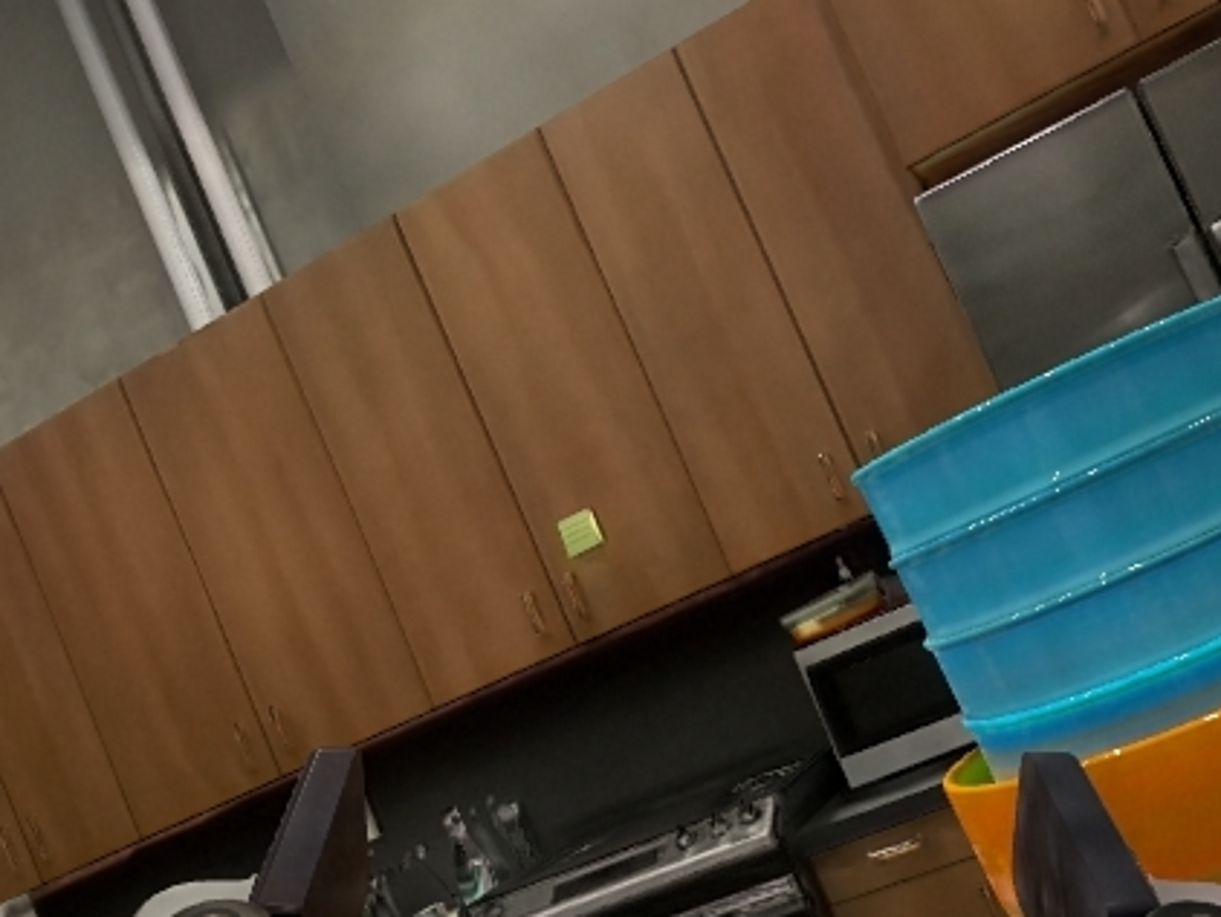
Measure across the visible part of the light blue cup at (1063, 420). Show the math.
Physical size ≈ 1.6 cm
Opposite edges: (1043, 376), (1087, 473)
Size in pixels = √((1087 − 1043)² + (473 − 376)²) = 107 px
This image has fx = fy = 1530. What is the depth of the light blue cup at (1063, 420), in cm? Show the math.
Depth = focal length × physical size / size in pixels = 1530 × 1.6 / 107 = 22.9 cm
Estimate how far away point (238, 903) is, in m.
0.157
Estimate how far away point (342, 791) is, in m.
0.184
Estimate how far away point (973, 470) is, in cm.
24.3
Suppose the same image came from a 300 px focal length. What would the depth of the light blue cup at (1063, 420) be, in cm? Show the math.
Depth = focal length × physical size / size in pixels = 300 × 1.6 / 107 = 4.5 cm
